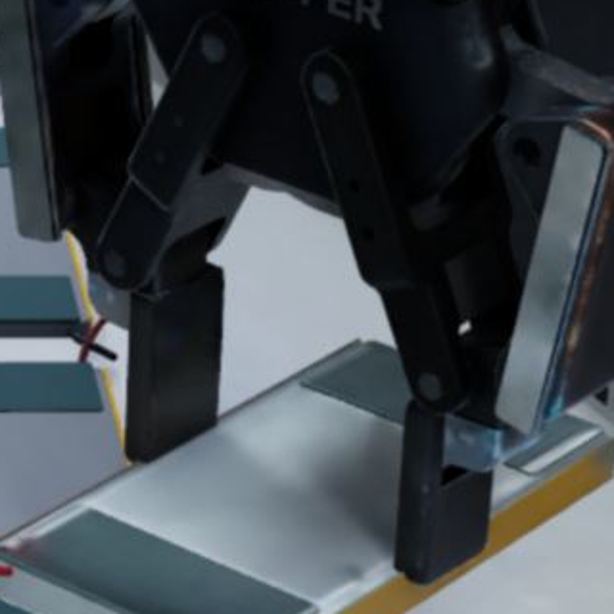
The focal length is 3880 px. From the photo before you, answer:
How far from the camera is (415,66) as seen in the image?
67.4 centimetres

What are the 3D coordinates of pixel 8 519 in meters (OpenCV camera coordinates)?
(-0.063, 0.044, 0.812)

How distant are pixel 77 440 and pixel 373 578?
151mm

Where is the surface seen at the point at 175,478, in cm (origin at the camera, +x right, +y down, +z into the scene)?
(-2.5, 3.3, 74.2)

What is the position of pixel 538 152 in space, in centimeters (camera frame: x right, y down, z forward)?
(4.0, -2.6, 66.8)

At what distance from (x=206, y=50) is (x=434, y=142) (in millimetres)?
46

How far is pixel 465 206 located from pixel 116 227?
7.0 centimetres

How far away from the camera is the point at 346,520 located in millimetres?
731

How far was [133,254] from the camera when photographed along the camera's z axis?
0.726m

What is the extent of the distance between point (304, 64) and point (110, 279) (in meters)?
0.068

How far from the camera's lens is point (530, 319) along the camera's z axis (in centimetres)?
67.1

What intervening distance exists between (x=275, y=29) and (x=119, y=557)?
0.102 meters

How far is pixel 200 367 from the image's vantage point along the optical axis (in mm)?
751

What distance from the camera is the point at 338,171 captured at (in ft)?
2.243

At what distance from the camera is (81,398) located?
866 mm

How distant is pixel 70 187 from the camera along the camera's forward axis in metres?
0.734

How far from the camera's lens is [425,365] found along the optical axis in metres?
0.691
